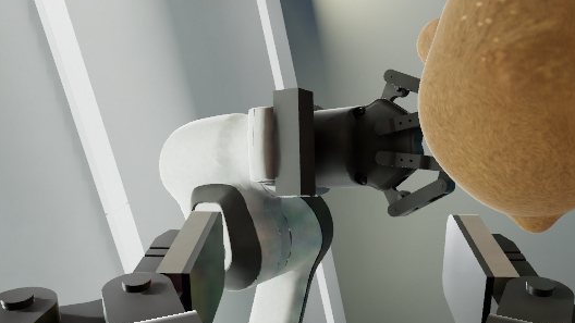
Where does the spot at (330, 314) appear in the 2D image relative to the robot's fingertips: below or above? Below.
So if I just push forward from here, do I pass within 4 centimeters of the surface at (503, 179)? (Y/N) N.
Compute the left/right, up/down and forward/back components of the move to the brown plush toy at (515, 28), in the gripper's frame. 3.9 inches to the right, 1.5 inches up, 7.7 inches forward.
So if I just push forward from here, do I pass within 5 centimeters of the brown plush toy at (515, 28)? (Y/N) N.
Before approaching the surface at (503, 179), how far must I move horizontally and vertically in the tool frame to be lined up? 3.8 inches to the right, 1.7 inches down.
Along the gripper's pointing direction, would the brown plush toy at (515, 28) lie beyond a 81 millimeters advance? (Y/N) Y.
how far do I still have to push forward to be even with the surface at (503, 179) 7.4 inches.
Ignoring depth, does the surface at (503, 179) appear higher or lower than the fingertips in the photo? Higher.
